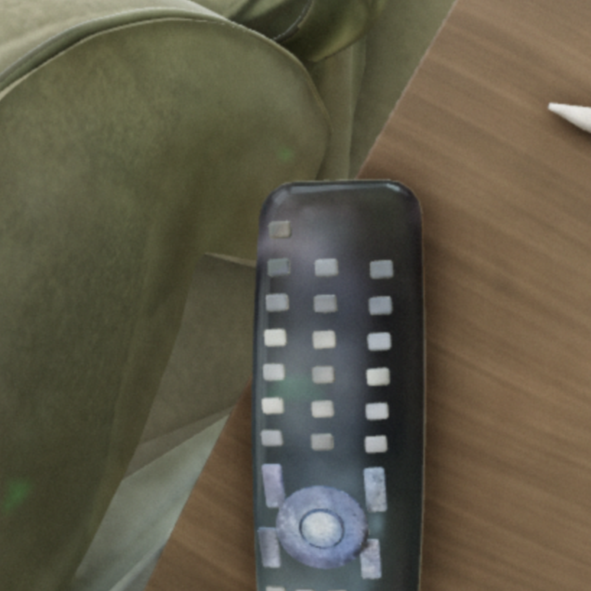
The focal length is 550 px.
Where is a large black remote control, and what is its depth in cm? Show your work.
Location: (354, 577)
Opposite edges: (252, 468), (424, 468)
Size in pixels = 424 - 252 = 172 px
Physical size ≈ 5.1 cm
Depth = focal length * physical size / size in pixels = 550 * 5.1 / 172 = 16.3 cm
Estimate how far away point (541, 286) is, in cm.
17.8
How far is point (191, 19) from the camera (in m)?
0.21
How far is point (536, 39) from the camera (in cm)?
17.9
